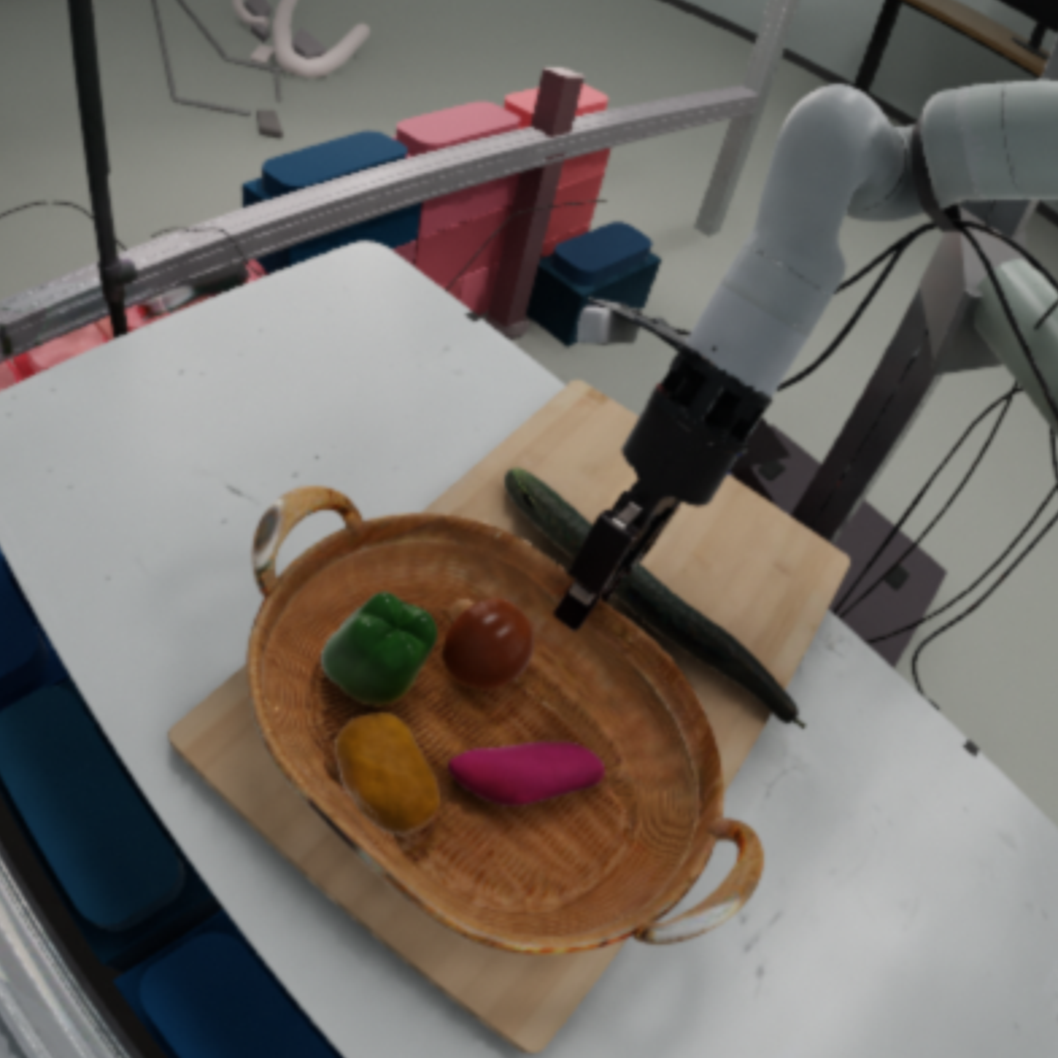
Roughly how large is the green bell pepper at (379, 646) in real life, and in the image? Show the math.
True size ≈ 6.4 cm
Endpoints: (346, 618), (415, 677)
Apparent size = √((415 − 346)² + (677 − 618)²) = 91 px
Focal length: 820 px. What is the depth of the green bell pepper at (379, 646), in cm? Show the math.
Distance = focal length × true size ÷ apparent size = 820 × 6.4 ÷ 91 = 57.7 cm
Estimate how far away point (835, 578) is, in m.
0.74
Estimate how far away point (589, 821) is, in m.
0.56
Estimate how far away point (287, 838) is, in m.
0.54
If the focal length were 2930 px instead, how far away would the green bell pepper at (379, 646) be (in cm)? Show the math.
Distance = focal length × true size ÷ apparent size = 2930 × 6.4 ÷ 91 = 206.1 cm
